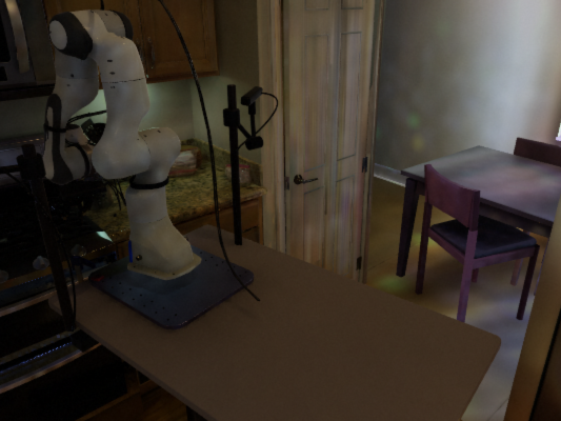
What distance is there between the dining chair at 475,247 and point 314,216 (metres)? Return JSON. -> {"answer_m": 0.85}
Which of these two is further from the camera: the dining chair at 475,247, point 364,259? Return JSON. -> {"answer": "point 364,259"}
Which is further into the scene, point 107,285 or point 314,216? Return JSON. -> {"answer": "point 314,216"}
